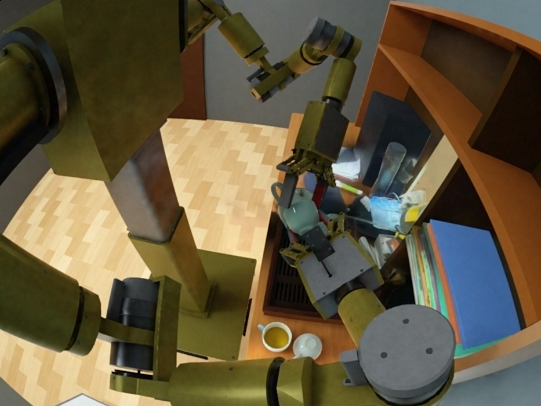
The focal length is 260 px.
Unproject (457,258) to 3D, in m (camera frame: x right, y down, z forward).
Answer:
(0.325, 0.093, 0.362)

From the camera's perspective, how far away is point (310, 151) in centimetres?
43.2

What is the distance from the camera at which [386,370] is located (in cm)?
11.4

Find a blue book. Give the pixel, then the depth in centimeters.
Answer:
(483, 304), 29.7 centimeters

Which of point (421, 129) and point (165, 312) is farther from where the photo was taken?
point (421, 129)

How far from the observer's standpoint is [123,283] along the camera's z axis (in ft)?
0.923

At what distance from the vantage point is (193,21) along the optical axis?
54.3cm

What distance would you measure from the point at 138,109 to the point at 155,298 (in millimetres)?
322

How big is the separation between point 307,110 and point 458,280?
39.6cm

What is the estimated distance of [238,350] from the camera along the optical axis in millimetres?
923

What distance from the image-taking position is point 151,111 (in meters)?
0.449

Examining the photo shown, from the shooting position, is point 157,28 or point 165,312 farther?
point 157,28

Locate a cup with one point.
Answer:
(271,337)

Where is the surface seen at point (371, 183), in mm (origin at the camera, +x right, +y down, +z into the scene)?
(369, -75, 897)

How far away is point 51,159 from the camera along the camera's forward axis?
1.170 feet

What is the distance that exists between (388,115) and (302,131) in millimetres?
424

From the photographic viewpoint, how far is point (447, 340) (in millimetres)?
110

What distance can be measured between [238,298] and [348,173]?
703 millimetres
